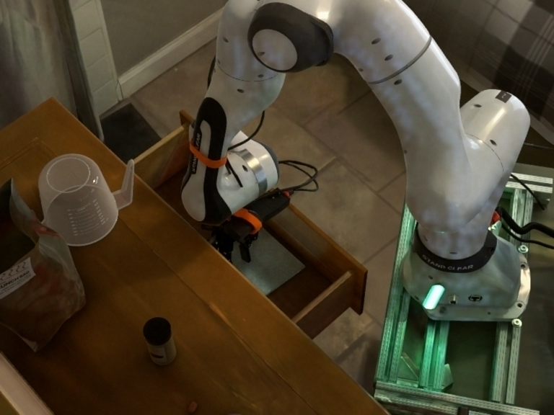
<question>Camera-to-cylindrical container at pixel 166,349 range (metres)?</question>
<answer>1.51</answer>
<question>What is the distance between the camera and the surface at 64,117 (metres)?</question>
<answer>1.85</answer>
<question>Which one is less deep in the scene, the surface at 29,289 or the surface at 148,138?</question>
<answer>surface at 29,289</answer>
